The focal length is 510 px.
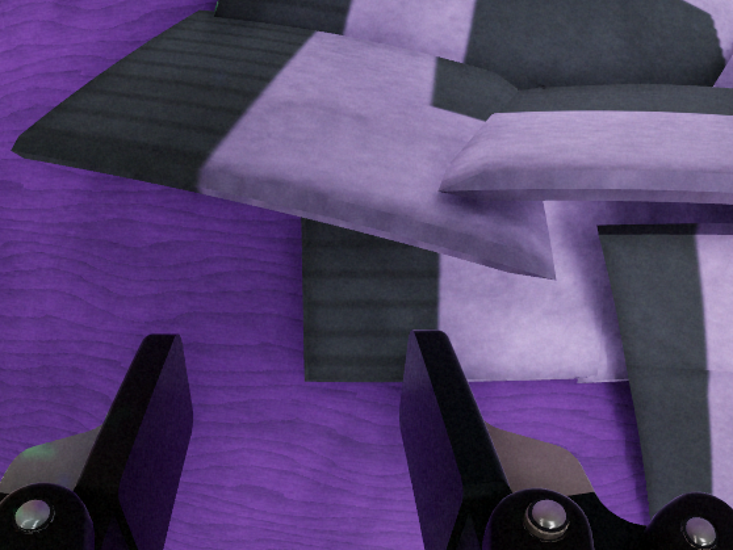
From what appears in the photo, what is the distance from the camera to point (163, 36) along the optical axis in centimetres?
9.5

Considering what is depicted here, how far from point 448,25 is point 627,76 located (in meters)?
0.045

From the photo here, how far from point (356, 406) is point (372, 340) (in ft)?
0.064

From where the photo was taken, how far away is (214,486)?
130 mm

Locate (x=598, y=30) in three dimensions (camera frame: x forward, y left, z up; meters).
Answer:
(0.107, -0.058, 0.060)

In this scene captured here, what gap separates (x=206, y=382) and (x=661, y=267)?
111mm

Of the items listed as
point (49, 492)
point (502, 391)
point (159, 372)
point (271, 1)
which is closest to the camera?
point (49, 492)

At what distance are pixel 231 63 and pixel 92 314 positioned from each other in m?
0.079

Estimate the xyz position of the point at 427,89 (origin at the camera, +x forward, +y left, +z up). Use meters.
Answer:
(0.093, -0.012, 0.035)

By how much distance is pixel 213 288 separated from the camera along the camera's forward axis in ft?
0.405

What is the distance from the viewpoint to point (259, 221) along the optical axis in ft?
0.400

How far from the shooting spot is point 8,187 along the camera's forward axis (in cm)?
12.0

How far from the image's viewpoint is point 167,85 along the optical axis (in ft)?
0.255

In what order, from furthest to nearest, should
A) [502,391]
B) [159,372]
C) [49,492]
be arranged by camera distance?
[502,391]
[159,372]
[49,492]

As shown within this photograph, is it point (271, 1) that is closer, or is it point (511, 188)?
point (511, 188)

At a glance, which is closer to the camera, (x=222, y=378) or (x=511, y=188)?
(x=511, y=188)

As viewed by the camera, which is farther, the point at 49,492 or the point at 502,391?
the point at 502,391

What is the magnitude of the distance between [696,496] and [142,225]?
0.128 meters

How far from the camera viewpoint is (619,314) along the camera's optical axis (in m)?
0.108

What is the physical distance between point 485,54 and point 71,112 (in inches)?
3.45

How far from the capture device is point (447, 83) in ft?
0.320

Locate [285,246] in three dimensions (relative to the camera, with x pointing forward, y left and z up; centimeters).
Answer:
(12.3, 2.0, 0.7)

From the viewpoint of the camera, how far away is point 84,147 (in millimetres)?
62
